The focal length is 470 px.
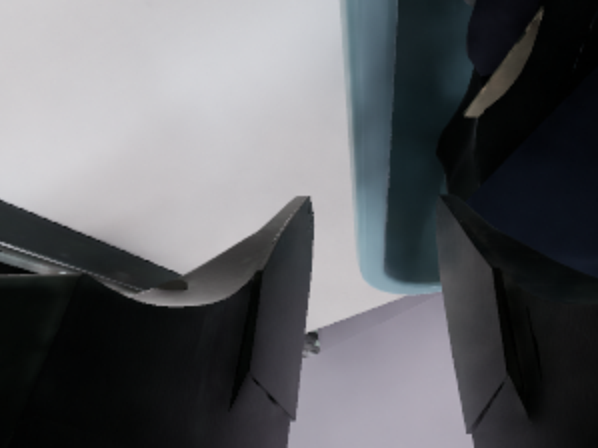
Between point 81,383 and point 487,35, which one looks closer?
point 81,383

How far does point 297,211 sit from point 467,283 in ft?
0.17

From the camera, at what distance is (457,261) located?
0.11 metres

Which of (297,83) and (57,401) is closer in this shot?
(57,401)

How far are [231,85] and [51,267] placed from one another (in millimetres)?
186

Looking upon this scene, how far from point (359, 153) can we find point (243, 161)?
143 mm

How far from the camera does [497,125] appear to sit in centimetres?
18.0

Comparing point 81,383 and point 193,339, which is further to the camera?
point 193,339

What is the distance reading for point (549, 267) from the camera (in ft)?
0.25

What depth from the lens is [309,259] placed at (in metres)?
0.14

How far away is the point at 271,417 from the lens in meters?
0.10

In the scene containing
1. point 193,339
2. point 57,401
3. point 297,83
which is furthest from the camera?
point 297,83

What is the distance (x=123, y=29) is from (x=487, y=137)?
15.0cm

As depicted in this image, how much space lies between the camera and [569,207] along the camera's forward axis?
0.482 feet

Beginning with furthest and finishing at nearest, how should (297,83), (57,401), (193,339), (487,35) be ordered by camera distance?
1. (297,83)
2. (487,35)
3. (193,339)
4. (57,401)

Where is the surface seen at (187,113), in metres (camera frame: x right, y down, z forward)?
(-0.049, -0.053, 0.233)

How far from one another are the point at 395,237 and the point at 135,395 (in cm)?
19.1

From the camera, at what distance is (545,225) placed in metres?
0.16

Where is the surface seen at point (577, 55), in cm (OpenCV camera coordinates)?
(9.2, -5.5, 13.7)

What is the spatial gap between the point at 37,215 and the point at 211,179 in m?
0.10

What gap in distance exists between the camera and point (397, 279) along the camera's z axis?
0.22m

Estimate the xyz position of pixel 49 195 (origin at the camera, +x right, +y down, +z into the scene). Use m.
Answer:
(-0.125, -0.016, 0.274)

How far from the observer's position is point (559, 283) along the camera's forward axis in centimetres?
6.5
